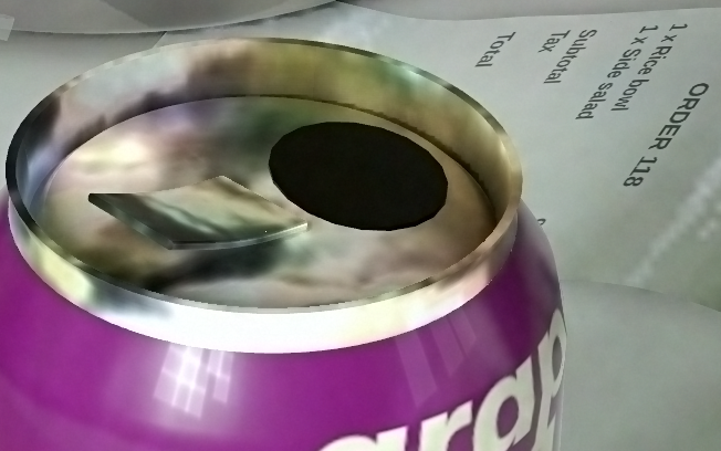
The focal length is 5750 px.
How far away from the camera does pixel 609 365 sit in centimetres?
79.8

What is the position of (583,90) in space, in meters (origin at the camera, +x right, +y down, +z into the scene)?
(0.032, -0.020, 0.836)

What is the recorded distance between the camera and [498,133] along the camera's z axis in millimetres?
615

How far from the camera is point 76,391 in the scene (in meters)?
0.592

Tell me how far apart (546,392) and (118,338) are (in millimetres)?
48

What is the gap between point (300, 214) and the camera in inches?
23.96

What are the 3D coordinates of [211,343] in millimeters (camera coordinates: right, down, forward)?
(-15, 12, 587)

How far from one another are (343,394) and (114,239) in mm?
33

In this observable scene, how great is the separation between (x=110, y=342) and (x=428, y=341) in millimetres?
33

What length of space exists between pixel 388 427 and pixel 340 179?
0.035m

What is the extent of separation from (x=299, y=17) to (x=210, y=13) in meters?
0.018

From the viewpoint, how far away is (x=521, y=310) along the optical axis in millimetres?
603

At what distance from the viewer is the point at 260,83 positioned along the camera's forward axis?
0.631 metres

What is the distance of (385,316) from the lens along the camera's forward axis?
589 millimetres

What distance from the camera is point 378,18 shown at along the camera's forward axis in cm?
87.2

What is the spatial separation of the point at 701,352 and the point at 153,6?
10.7 cm

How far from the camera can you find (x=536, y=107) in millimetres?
835

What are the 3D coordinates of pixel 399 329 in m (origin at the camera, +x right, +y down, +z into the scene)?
(0.004, 0.011, 0.591)
